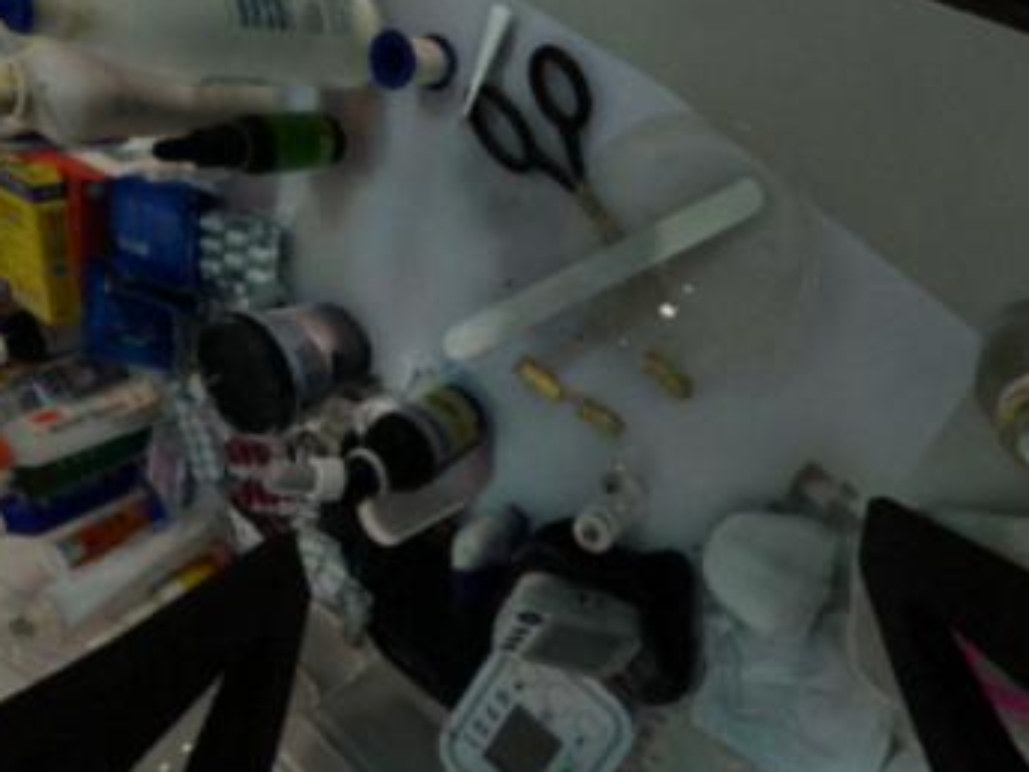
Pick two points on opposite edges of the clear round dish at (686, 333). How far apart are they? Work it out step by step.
Actual size ≈ 11.7 cm
Edges: (695, 110), (695, 377)
Size in the image = 377 - 110 = 267 px
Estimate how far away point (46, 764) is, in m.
0.060
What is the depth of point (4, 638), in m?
0.509
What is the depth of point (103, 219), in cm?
54.6
